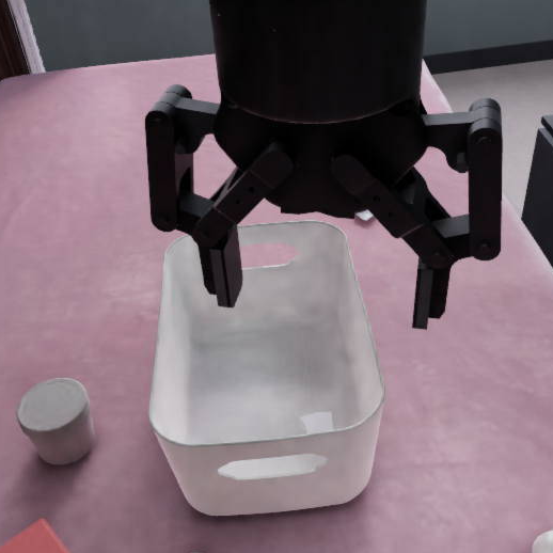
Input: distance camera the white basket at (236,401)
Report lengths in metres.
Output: 0.606
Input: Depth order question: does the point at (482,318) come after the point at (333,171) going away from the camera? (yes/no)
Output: yes
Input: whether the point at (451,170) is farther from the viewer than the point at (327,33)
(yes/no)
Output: yes
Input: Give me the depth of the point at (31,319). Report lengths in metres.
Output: 0.713
